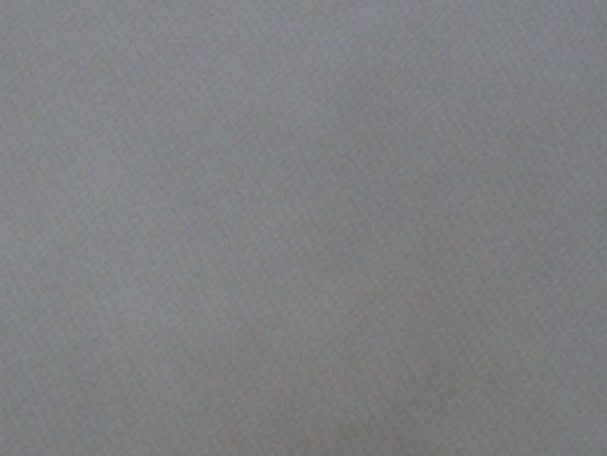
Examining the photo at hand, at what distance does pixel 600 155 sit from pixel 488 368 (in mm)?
29

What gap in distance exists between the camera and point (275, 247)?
102 mm

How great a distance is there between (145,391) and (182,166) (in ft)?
0.088

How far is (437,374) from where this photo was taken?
0.320 ft

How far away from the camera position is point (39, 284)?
101mm

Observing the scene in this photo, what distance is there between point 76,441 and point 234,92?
0.147 feet

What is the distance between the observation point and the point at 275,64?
0.352 feet

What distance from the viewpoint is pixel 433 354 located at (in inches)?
3.86

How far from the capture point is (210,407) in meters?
0.097

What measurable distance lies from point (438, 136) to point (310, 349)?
29 mm

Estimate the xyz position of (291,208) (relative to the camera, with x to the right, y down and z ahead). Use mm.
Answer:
(-1, -2, 103)

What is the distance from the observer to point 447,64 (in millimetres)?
107

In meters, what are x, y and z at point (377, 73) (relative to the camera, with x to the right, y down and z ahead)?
(0.009, -0.018, 0.107)

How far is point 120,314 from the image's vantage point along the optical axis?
10.0 cm

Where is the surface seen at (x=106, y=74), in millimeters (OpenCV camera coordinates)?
(-24, -18, 108)

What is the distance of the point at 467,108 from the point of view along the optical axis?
105 mm
